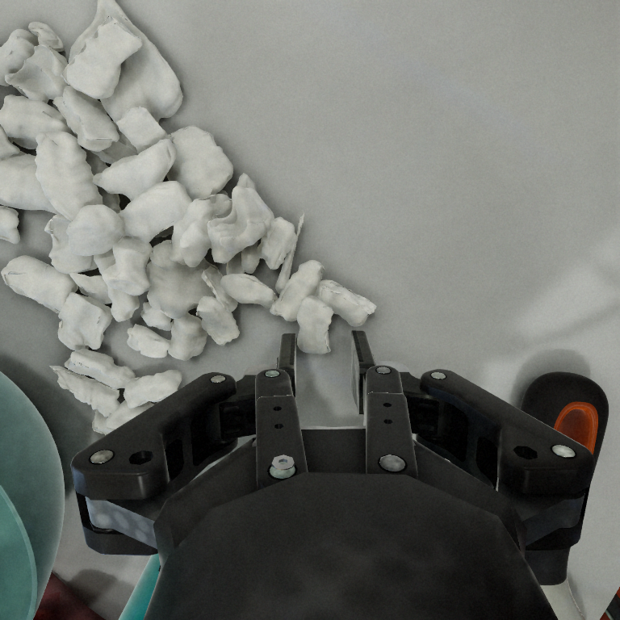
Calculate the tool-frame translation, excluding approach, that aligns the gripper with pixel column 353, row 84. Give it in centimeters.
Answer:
Right by 1.1 centimeters; up by 11.2 centimeters
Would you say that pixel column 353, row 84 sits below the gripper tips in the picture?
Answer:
No
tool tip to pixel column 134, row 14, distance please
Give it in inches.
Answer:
About 6.1 inches
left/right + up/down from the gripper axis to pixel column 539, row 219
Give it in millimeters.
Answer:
Right by 93 millimeters; up by 59 millimeters
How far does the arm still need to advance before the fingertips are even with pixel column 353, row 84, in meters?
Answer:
About 0.010 meters
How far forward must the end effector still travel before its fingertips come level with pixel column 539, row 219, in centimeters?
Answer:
About 1.1 centimeters
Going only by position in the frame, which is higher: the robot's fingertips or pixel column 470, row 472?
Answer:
The robot's fingertips
